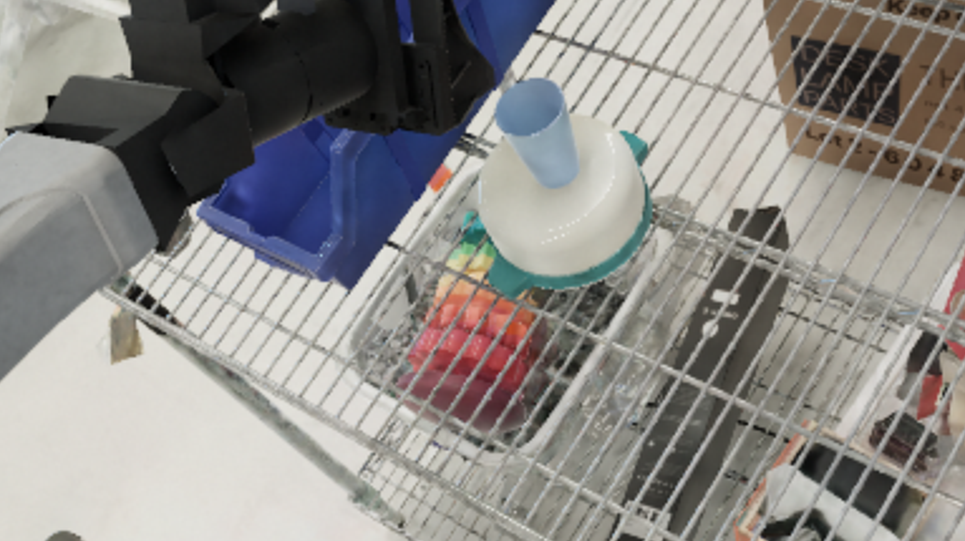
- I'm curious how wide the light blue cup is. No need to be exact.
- The real width of the light blue cup is roughly 0.04 m.
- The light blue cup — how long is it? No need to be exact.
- In real life, the light blue cup is about 0.08 m long.
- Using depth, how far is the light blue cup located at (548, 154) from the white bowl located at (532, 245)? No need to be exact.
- From the light blue cup located at (548, 154) to the white bowl located at (532, 245) it is 0.07 m.
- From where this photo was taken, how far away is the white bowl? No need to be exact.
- The z-distance from the camera to the white bowl is 0.83 m.
